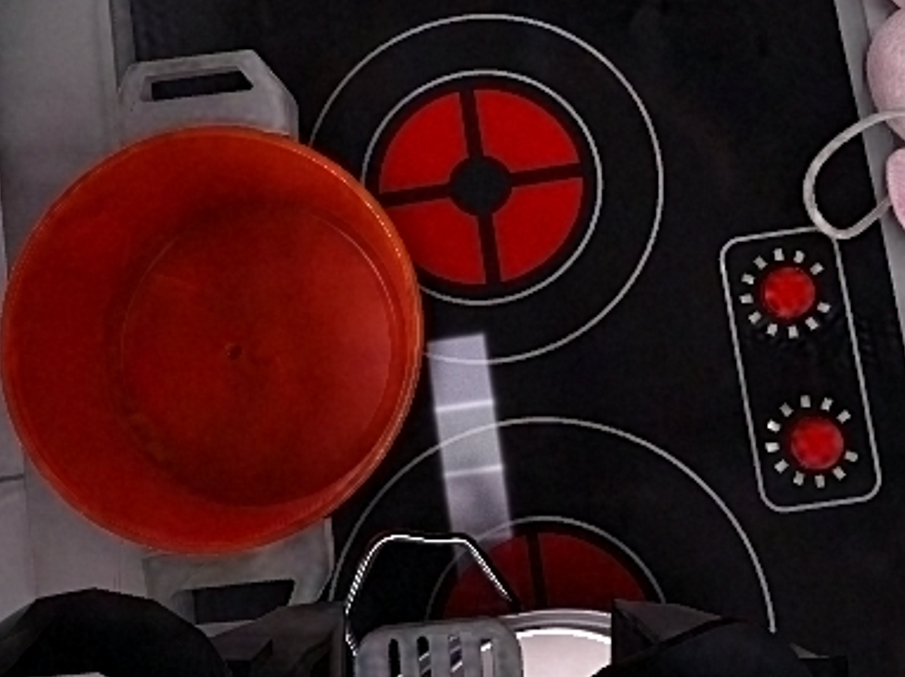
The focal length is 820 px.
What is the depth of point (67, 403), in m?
0.180
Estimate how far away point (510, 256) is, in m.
0.204
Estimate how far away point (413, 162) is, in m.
0.208
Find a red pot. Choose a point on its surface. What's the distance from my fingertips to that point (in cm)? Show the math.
Where the fingertips would meet: at (478, 658), depth ≈ 13.4 cm
Red pot: at (178, 271), depth ≈ 20.4 cm
Ahead = object depth − fingertip depth = 20.4 − 13.4 = 7.0 cm
Right of the fingertips ≈ -7.1 cm
Down from the fingertips ≈ -6.8 cm
Distance = √(ahead² + right² + down²) = √(7.0² + (-7.1)² + (-6.8)²) = 12.1 cm
